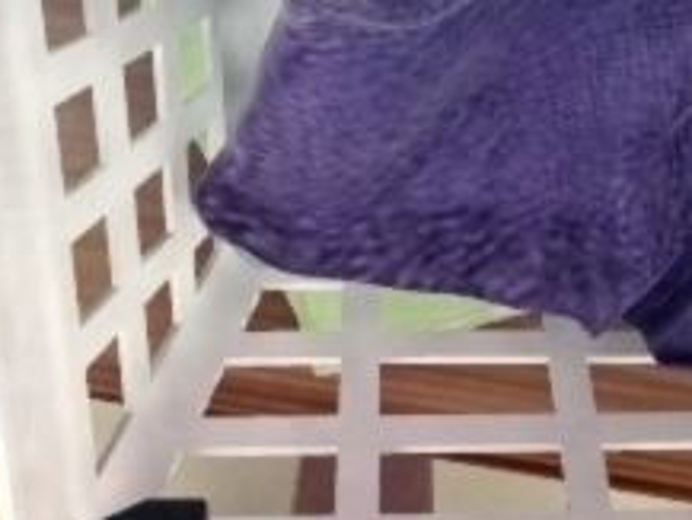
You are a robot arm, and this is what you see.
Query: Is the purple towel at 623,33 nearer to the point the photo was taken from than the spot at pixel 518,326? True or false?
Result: true
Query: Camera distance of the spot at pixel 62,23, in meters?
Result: Its depth is about 0.207 m.
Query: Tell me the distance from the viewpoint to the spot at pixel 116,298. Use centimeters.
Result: Looks like 16.6 cm.
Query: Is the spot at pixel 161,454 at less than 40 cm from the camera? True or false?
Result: true
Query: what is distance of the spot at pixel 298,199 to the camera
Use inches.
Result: The depth is 6.8 in.
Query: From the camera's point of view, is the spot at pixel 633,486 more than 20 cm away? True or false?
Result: true
